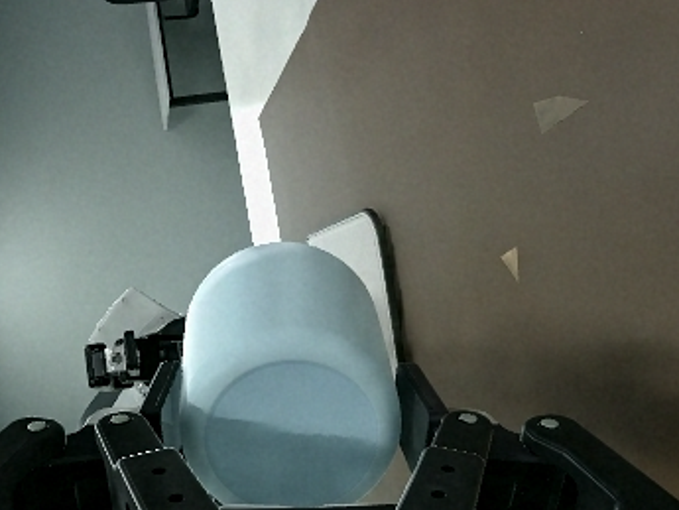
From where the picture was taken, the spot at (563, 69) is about 35.2 centimeters away.
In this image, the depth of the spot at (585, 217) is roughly 36.2 centimeters.
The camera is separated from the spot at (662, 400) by 30.9 centimeters.
